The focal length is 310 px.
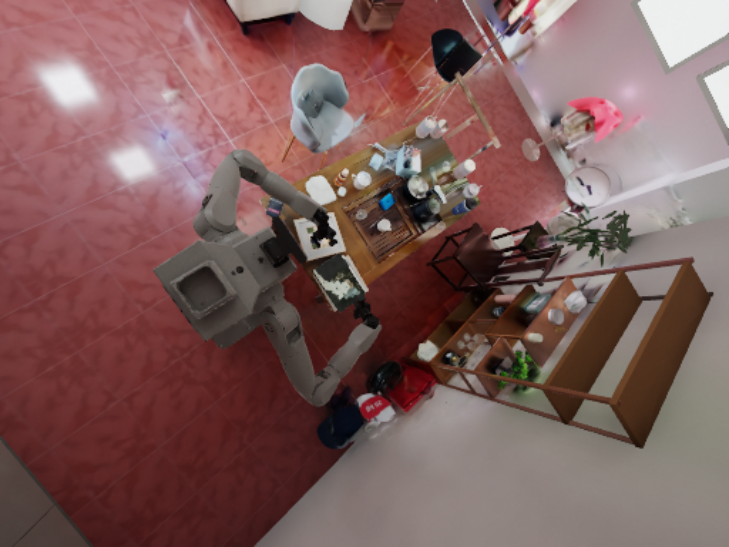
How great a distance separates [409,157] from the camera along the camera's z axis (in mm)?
2088

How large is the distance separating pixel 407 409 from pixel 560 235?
73.46 inches

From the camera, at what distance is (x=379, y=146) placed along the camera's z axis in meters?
2.132

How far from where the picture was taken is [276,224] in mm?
1016

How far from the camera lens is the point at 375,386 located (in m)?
2.492

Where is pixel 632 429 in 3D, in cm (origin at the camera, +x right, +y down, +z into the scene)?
(107.5, 62.5, 123.3)

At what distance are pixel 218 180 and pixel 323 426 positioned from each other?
200.8 cm

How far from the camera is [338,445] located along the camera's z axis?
2390 millimetres

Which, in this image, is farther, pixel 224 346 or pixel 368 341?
pixel 224 346

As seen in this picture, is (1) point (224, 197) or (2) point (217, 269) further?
(1) point (224, 197)

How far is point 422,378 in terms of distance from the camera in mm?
2487

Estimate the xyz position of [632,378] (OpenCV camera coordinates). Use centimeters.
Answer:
(111.5, 43.5, 127.9)

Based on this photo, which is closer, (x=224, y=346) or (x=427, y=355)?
(x=224, y=346)

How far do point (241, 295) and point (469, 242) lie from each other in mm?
2210

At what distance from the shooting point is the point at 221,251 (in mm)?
951

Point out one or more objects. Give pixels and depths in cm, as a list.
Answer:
- grey chair (326, 118): 236.6 cm
- bonsai (504, 363): 197.3 cm
- high backed chair (474, 249): 272.0 cm
- wooden tea tray (399, 227): 217.4 cm

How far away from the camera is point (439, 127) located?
7.285 feet

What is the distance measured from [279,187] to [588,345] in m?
1.795
